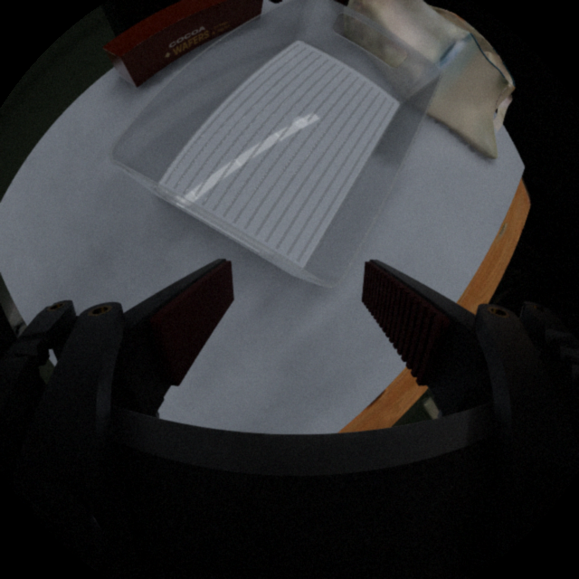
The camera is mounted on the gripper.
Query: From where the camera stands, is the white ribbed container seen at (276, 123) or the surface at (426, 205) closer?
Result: The white ribbed container seen at (276, 123), it seems.
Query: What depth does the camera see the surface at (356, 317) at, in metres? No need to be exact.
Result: It's 0.21 metres away.
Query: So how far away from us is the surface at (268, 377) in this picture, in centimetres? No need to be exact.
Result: 20 centimetres from the camera.
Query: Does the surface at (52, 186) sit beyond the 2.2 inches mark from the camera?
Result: yep
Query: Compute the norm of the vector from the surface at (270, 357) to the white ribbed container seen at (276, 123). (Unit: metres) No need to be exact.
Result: Roughly 0.21 metres.
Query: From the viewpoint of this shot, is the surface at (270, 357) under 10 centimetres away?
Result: nope
